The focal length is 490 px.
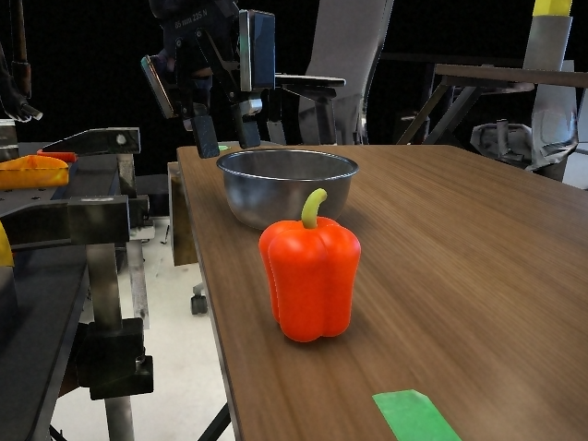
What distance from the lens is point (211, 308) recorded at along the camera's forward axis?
0.902 feet

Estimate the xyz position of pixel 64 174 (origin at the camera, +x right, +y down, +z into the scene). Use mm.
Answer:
(-202, -40, 429)

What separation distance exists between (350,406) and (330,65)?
5.434ft

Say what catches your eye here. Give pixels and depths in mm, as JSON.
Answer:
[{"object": "red bell pepper", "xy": [306, 294], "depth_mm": 227}, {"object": "orange wedge tray", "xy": [47, 174], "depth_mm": 423}, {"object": "grey cylinder", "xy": [546, 44], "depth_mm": 585}]

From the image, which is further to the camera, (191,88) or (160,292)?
(160,292)

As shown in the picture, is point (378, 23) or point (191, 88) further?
point (378, 23)

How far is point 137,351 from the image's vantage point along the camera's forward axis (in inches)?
12.59

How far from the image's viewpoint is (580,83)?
1.656ft

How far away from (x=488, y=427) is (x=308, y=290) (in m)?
0.09

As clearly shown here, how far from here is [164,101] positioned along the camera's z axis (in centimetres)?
44.6

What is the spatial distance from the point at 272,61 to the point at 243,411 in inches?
11.52

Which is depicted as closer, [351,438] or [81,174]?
[351,438]

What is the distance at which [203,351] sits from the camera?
4.685ft

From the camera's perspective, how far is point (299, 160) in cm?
46.5

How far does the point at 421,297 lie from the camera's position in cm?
29.6

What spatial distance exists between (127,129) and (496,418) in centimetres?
45.3

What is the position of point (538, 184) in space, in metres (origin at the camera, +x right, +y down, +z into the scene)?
(0.292, -0.042, 0.582)

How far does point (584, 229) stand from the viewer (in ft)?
1.42
